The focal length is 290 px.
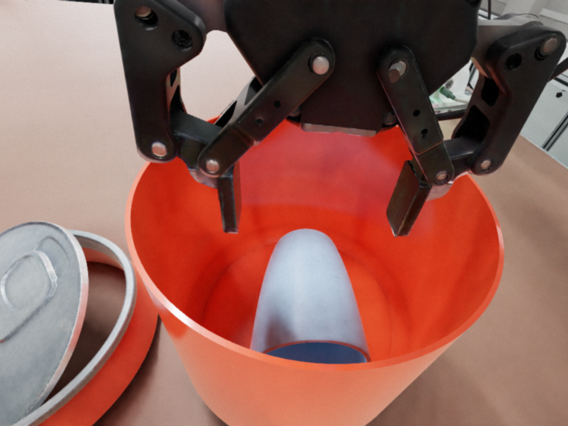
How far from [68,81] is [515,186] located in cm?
82.2

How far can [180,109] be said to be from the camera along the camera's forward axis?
0.426ft

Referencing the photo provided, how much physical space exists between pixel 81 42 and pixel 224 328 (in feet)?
2.74

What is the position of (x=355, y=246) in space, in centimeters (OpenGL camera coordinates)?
(7.6, -3.4, -29.2)

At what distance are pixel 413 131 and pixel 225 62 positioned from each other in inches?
29.05

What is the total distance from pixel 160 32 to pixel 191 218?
0.14 metres

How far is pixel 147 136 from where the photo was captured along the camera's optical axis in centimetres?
11.2

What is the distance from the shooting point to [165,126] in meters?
0.11

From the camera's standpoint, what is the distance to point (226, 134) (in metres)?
0.11

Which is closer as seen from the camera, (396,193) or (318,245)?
(396,193)

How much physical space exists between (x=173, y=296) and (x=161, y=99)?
0.14 m

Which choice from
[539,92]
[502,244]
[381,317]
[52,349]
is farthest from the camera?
[381,317]

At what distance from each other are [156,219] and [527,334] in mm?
346

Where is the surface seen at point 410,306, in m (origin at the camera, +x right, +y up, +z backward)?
(0.107, -0.078, -0.231)

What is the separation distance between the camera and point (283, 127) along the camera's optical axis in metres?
0.22

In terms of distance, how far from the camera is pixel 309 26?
0.09 metres

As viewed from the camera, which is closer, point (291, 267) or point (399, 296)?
point (291, 267)

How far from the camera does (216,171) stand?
0.401ft

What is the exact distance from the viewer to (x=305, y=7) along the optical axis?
8.5 centimetres

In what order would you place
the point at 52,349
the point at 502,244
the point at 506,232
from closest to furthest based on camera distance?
the point at 502,244
the point at 52,349
the point at 506,232

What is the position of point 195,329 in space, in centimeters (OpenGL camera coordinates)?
(-2.6, -3.6, -9.4)

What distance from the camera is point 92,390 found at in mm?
210

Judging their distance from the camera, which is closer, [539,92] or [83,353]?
[539,92]
